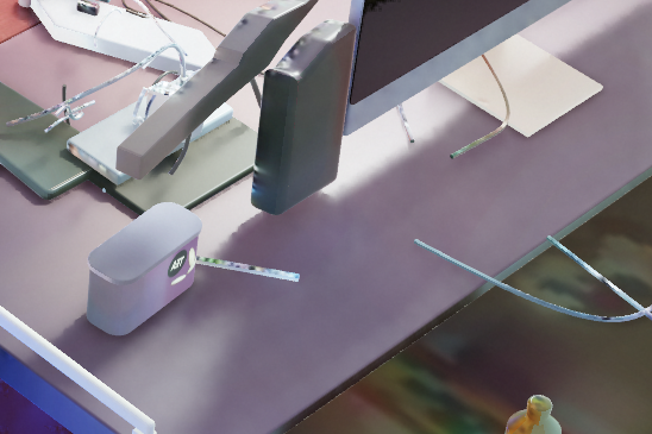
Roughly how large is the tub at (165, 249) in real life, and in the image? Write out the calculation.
Actual span ~ 16.4 cm
Edge pixels: (86, 309), (202, 223)
Span in the image = sqrt((202 - 86)**2 + (309 - 223)**2) = 144 px
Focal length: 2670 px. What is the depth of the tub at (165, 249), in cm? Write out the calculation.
Distance from the camera = focal length * actual span / span in the image = 2670 * 16.4 / 144 = 304.1 cm
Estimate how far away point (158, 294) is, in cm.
304.8
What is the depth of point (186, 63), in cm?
339.7
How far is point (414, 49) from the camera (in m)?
3.245
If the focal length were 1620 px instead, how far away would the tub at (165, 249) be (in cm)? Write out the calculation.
Distance from the camera = focal length * actual span / span in the image = 1620 * 16.4 / 144 = 184.5 cm
